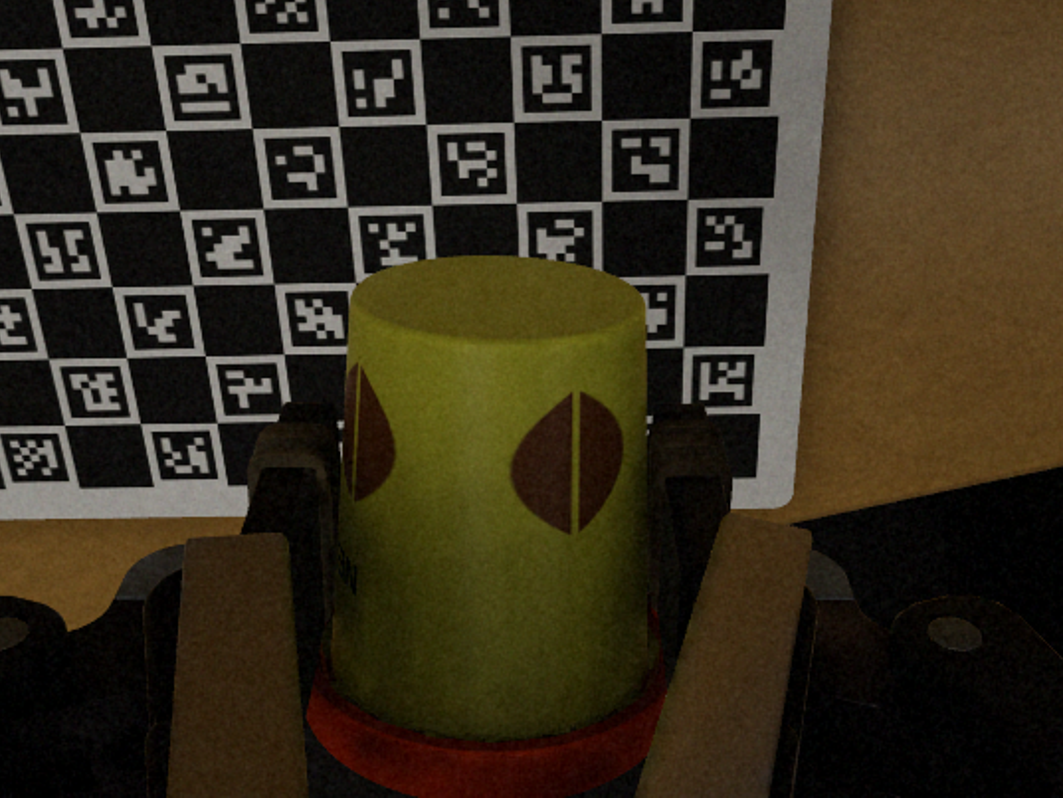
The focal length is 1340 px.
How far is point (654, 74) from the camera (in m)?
0.300
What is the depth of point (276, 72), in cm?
30.1
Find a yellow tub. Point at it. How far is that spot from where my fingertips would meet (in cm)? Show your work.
Where the fingertips would meet: pixel (494, 460), depth ≈ 18.3 cm
Yellow tub: pixel (440, 492), depth ≈ 15.2 cm
Forward = object depth - fingertip depth = 15.2 - 18.3 = -3.1 cm
Right of the fingertips ≈ -0.5 cm
Down from the fingertips ≈ 0.0 cm
Total distance = √(forward² + right² + down²) = √((-3.1)² + (-0.5)² + 0.0²) = 3.1 cm
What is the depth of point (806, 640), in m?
0.130
